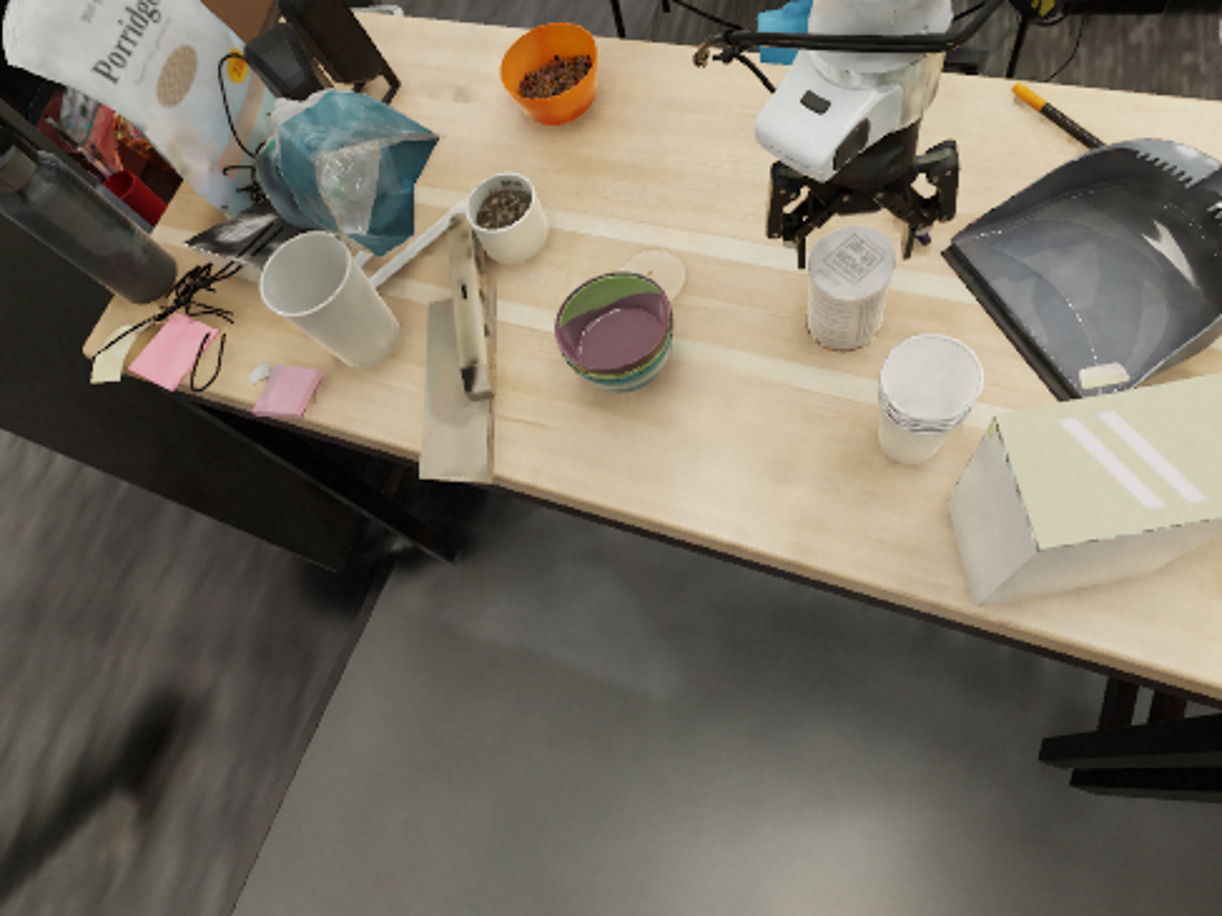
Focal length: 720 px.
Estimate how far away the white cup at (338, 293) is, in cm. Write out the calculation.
Actual span ≈ 8.9 cm
Edges: (309, 336), (358, 266)
Span in the image = √((358 - 309)² + (336 - 266)²) = 85 px
Distance = focal length × actual span / span in the image = 720 × 8.9 / 85 = 75.4 cm
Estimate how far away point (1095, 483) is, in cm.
48.8
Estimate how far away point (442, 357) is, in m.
0.808
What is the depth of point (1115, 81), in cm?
187.8
